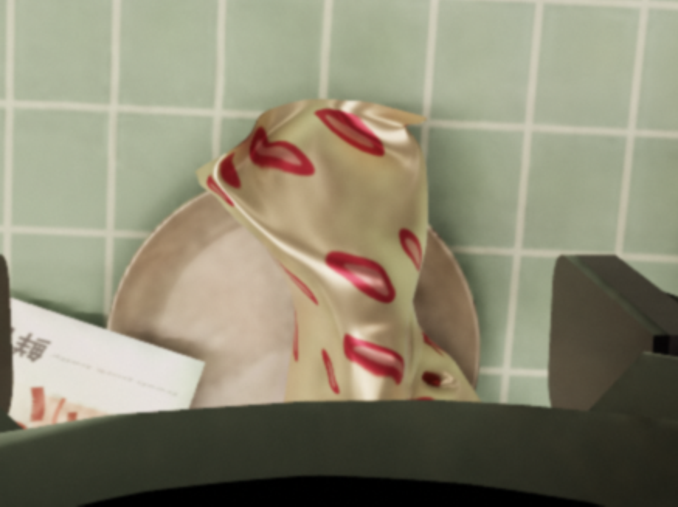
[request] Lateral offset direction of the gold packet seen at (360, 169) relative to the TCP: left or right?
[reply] Right
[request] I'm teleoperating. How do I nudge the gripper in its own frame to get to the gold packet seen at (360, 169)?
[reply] Right by 3.0 cm, down by 1.6 cm, forward by 22.2 cm
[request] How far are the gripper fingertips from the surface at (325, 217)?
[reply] 20.9 cm
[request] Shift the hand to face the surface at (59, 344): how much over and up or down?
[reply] Left by 7.8 cm, down by 8.6 cm
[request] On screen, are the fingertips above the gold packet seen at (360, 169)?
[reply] No
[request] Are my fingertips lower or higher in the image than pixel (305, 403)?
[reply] Higher
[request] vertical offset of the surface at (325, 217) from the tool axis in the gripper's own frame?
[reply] Down by 2.9 cm
